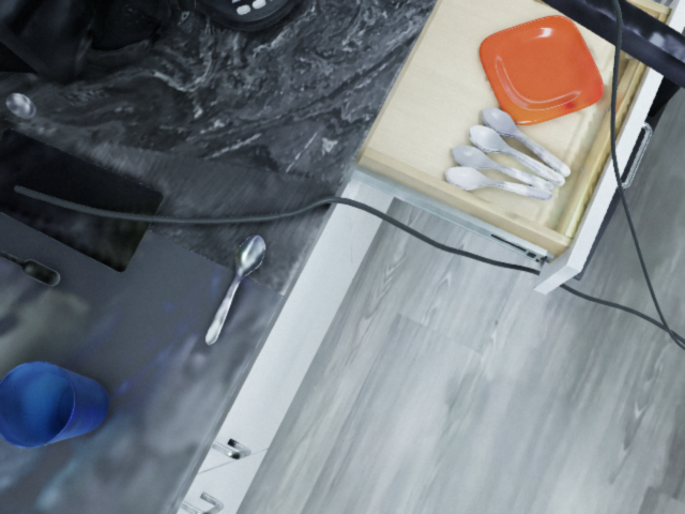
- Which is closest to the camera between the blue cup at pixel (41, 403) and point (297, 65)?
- the blue cup at pixel (41, 403)
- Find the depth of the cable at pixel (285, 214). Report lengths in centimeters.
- 76.8 cm
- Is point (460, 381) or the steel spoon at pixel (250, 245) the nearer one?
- the steel spoon at pixel (250, 245)
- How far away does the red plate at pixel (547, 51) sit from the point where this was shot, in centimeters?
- 98.3 cm
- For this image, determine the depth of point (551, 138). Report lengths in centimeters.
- 95.3 cm
